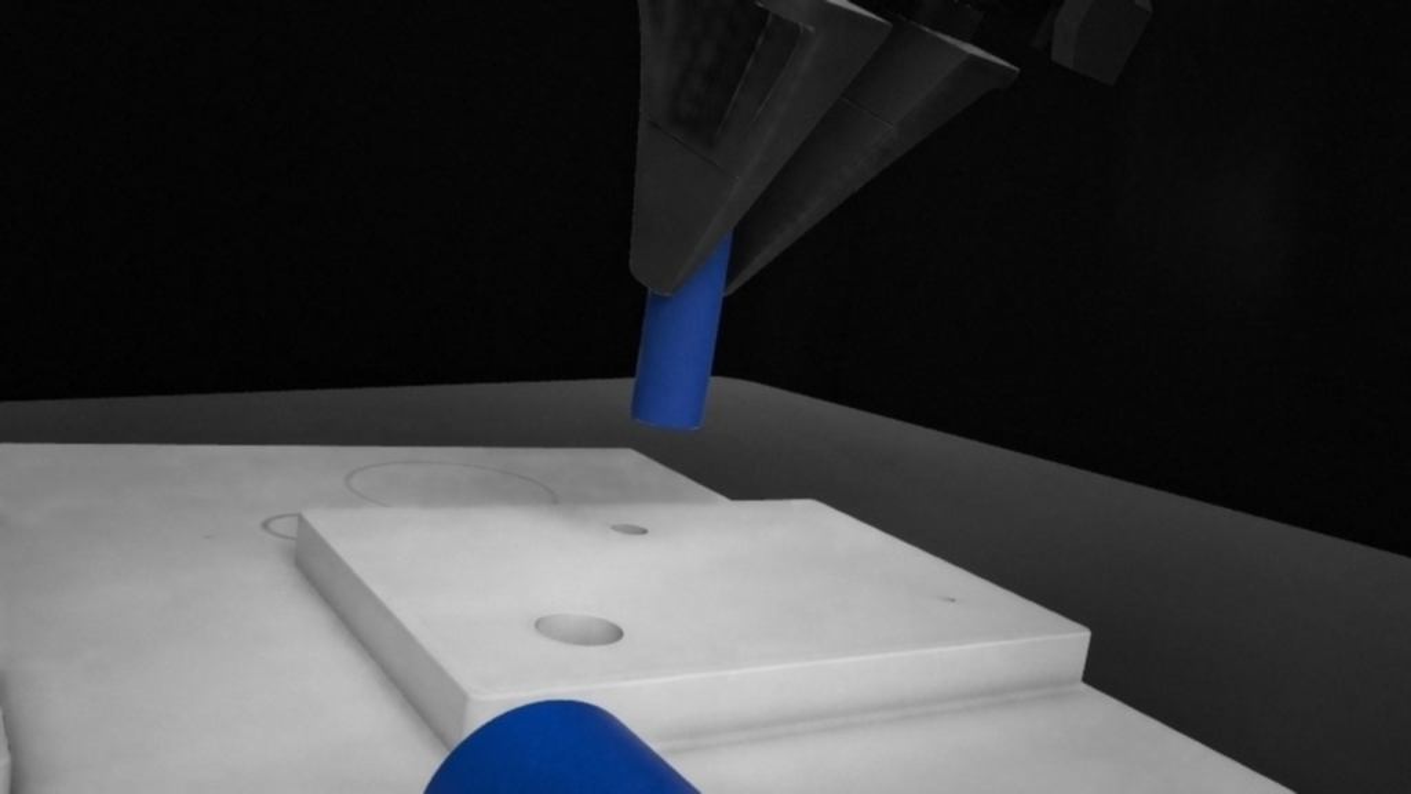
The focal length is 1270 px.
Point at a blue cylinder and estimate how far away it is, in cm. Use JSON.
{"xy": [663, 339], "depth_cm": 26.9}
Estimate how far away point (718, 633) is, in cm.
25.0
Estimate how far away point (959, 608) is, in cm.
28.8
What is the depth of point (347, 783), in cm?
19.9
